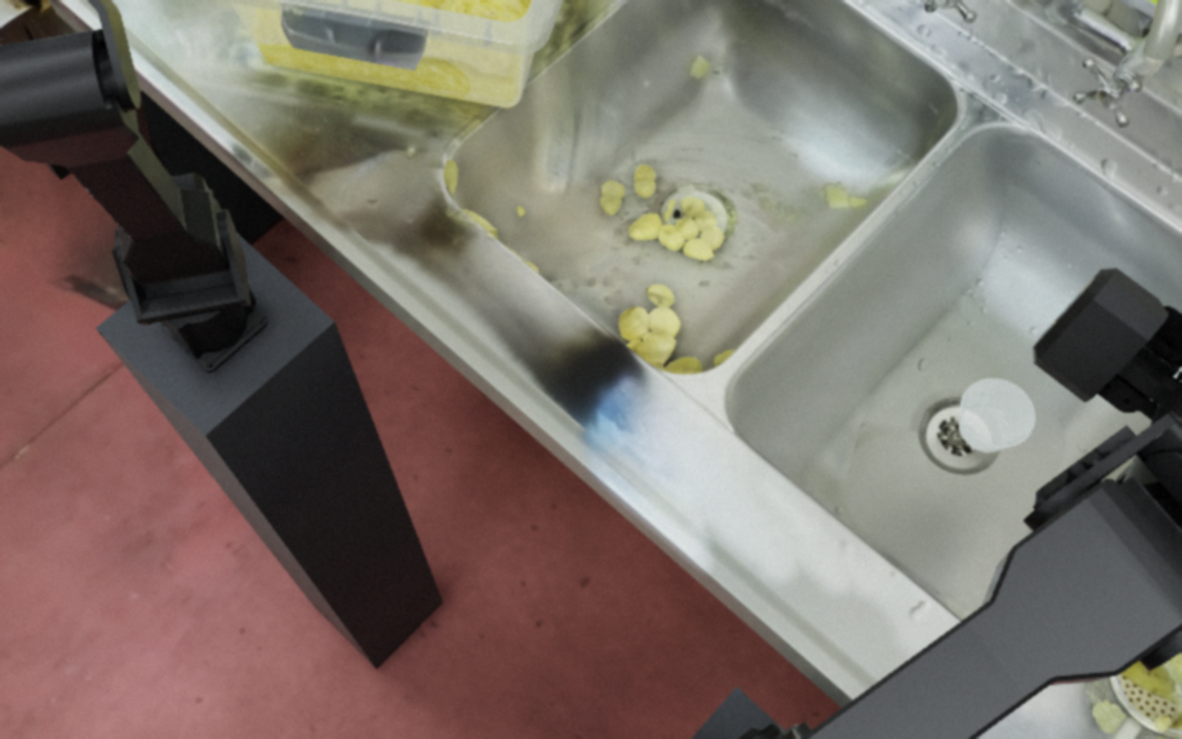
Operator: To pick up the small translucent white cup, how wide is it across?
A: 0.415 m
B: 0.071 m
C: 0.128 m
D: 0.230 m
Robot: B
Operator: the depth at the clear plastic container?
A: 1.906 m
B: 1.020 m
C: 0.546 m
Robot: B
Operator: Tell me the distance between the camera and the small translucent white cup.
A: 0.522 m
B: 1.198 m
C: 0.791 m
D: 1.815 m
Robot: B
